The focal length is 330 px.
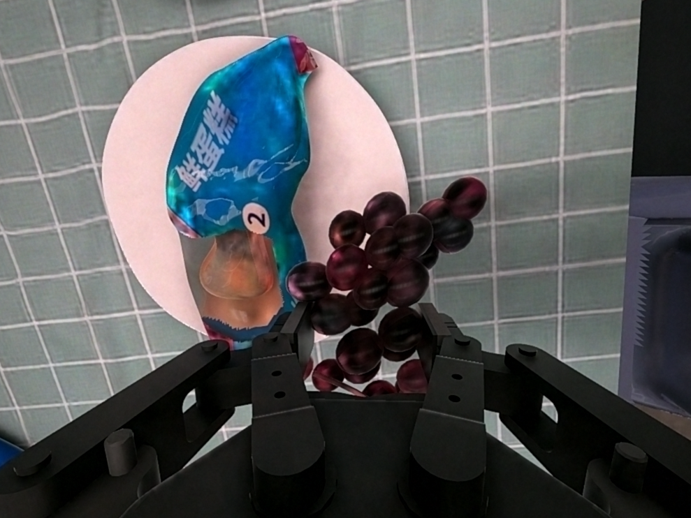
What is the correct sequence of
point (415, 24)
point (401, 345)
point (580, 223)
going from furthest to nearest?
point (580, 223)
point (415, 24)
point (401, 345)

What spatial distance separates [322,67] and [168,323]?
227mm

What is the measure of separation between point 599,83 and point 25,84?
394 mm

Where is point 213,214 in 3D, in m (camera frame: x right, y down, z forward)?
(-0.075, -0.025, 0.187)

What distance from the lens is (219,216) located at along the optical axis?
18.7 centimetres

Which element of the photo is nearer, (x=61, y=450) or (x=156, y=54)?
(x=61, y=450)

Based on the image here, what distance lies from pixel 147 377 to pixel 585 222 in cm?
27.5

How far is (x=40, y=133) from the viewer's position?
24.2cm

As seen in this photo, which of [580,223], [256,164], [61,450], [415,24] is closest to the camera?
[61,450]

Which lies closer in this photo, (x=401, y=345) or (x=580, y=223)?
(x=401, y=345)

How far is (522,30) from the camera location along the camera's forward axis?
0.210m

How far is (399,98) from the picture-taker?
223mm

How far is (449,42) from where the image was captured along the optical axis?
21.4 cm

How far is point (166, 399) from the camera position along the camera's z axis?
0.270 ft

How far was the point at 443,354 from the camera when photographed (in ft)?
0.326

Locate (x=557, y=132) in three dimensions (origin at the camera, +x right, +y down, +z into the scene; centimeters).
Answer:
(14.4, -8.6, 22.2)

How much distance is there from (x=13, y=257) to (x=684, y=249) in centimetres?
63.8

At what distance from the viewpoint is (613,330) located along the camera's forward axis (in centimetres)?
25.1

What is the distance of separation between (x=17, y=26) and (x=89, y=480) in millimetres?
312

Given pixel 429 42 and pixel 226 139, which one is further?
pixel 429 42

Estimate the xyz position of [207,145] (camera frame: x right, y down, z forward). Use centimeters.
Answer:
(-7.5, -6.2, 18.0)

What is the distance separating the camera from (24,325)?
280 millimetres

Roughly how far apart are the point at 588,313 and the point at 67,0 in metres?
0.430
